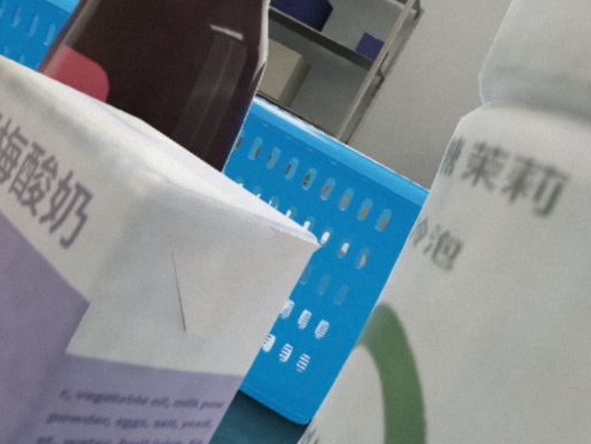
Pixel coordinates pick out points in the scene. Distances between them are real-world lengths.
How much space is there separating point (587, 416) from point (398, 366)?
0.019 meters

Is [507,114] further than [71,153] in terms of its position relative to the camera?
No

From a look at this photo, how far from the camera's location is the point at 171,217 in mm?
105

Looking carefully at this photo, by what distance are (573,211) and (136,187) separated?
60 millimetres

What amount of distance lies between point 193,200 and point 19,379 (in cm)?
3.6

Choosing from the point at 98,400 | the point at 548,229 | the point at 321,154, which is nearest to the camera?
the point at 548,229

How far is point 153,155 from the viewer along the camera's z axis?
119mm

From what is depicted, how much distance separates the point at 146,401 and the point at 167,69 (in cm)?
9.1

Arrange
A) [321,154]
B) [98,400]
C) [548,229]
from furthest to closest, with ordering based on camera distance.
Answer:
[321,154] > [98,400] > [548,229]

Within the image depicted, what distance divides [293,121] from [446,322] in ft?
0.627

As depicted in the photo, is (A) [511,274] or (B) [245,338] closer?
(A) [511,274]

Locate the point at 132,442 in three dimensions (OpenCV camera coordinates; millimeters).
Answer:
(-26, 35, 120)

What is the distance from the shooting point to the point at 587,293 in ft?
0.201

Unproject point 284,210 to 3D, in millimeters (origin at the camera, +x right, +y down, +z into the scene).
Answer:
(-4, -4, 277)

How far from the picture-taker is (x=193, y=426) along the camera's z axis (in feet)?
0.424

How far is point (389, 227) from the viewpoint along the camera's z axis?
0.880 ft

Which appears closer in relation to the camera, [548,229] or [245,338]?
[548,229]

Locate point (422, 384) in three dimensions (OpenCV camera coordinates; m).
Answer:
(0.012, 0.015, 0.070)

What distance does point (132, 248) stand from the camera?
0.103 meters

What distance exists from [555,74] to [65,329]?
7.2 centimetres

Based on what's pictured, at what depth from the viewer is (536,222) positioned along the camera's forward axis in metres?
0.065

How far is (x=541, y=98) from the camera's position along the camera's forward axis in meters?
0.071

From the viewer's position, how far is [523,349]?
6.4 cm
